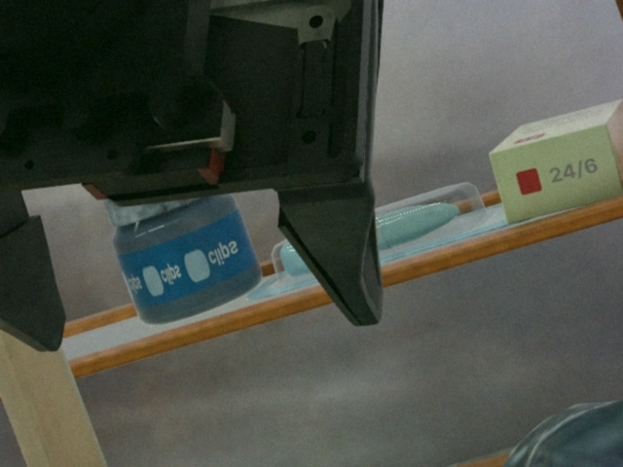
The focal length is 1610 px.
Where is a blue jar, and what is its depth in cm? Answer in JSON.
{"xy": [212, 263], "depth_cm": 79.4}
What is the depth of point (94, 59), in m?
0.35
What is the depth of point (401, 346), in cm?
95.7
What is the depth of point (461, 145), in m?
0.93
